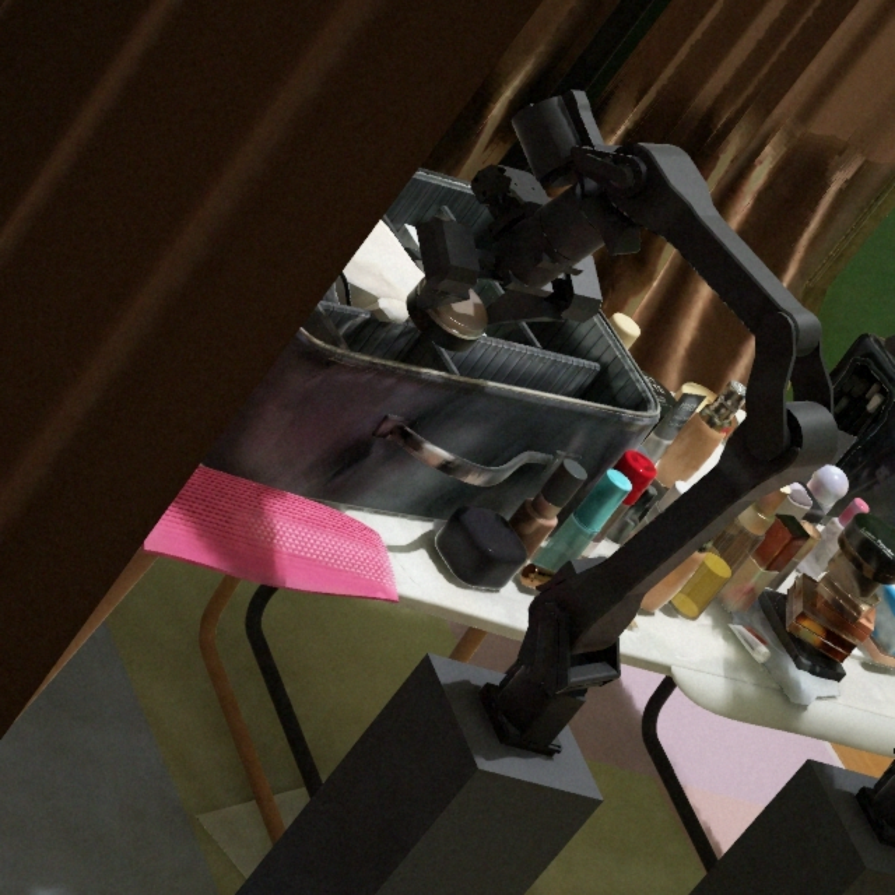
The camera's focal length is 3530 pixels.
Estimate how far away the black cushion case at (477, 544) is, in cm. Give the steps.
Actual size ≈ 7.7 cm
Opposite edges: (447, 521), (514, 574)
Size in pixels = √((514 − 447)² + (574 − 521)²) = 85 px
Distance from the camera = focal length × actual size ÷ size in pixels = 3530 × 7.7 ÷ 85 = 319.8 cm
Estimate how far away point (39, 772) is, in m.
3.305
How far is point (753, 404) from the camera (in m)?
2.845
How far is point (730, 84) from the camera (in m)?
4.107
